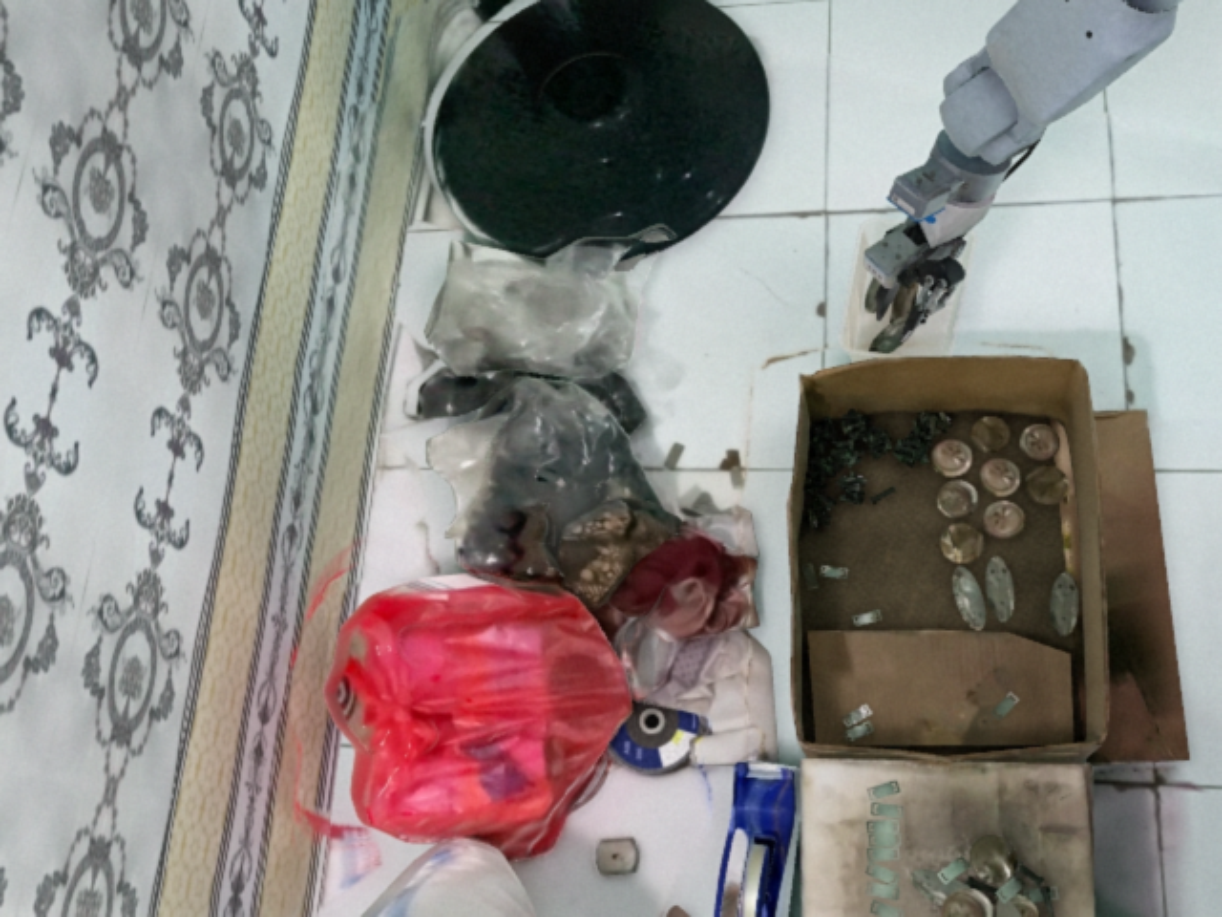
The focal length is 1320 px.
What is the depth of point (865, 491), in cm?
142.1
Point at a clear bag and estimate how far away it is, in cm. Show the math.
Position in the image: (541, 484)
Endpoints: (450, 486), (633, 453)
Size in the image = √((633 - 450)² + (486 - 453)²) = 186 px
Physical size ≈ 20.5 cm
Depth = focal length · physical size / size in the image = 1320 · 20.5 / 186 = 145.5 cm
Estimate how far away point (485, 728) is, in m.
1.277
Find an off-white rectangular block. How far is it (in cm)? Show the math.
Position in the image: (1032, 807)
Endpoints: (800, 837), (1094, 837)
Size in the image = 1094 - 800 = 294 px
Physical size ≈ 25.5 cm
Depth = focal length · physical size / size in the image = 1320 · 25.5 / 294 = 114.5 cm
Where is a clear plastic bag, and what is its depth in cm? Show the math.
Position in the image: (493, 291)
Endpoints: (429, 315), (641, 299)
Size in the image = √((641 - 429)² + (315 - 299)²) = 213 px
Physical size ≈ 24.6 cm
Depth = focal length · physical size / size in the image = 1320 · 24.6 / 213 = 152.5 cm
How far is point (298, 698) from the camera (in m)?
1.356
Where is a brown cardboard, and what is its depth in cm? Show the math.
Position in the image: (1117, 532)
Endpoints: (788, 565), (1164, 557)
Size in the image = √((1164 - 788)² + (565 - 557)²) = 376 px
Physical size ≈ 37.8 cm
Depth = focal length · physical size / size in the image = 1320 · 37.8 / 376 = 132.7 cm
